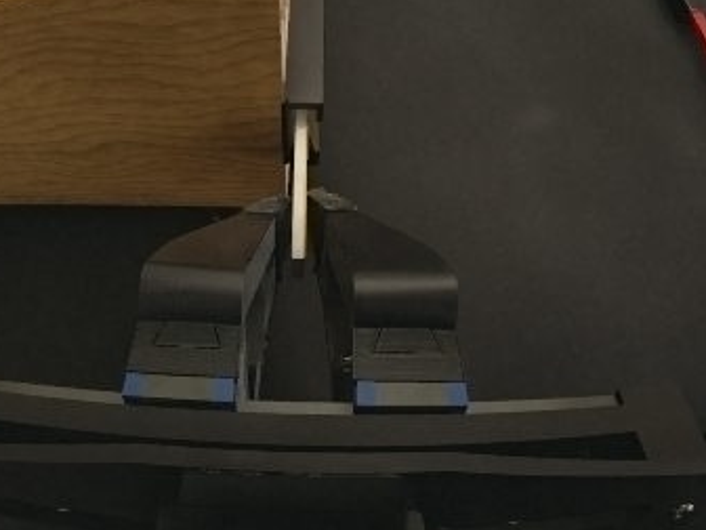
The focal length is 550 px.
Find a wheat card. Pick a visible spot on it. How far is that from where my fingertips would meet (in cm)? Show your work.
Where the fingertips would meet: pixel (299, 208), depth ≈ 16.6 cm
Wheat card: pixel (297, 207), depth ≈ 14.6 cm
Forward = object depth − fingertip depth = 14.6 − 16.6 = -2.0 cm
Right of the fingertips ≈ 0.0 cm
Down from the fingertips ≈ 0.2 cm
Distance = √(forward² + right² + down²) = √((-2.0)² + 0.0² + 0.2²) = 2.0 cm
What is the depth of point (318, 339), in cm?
20.9
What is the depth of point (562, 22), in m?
0.258
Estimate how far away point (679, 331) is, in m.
0.212
